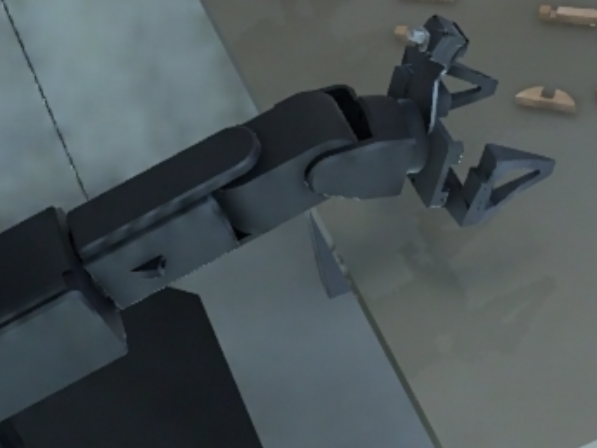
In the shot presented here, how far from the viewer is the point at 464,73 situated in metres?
1.01

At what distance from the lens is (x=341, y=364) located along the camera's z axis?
190.8 cm

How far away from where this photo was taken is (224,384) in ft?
5.34

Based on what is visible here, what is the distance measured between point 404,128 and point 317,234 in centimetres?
95.8

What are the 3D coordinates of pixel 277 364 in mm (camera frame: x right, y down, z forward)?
(-31, 214, 1927)

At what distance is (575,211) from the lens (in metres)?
1.02

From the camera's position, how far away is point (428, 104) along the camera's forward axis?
0.92 m

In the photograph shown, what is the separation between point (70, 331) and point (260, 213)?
0.16 metres

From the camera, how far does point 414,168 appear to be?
0.95 m

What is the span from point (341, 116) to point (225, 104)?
1.07 metres

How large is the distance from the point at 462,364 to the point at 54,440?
2.675 ft

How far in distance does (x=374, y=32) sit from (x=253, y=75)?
12.6 cm

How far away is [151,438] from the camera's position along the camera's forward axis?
1594 mm

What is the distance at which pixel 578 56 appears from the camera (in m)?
1.14

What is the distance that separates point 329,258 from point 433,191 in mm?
986

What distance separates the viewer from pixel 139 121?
1942 millimetres

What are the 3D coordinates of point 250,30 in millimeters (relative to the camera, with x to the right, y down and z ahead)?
(-48, -192, 1239)

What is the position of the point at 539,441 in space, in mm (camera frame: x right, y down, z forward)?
(173, 157, 892)
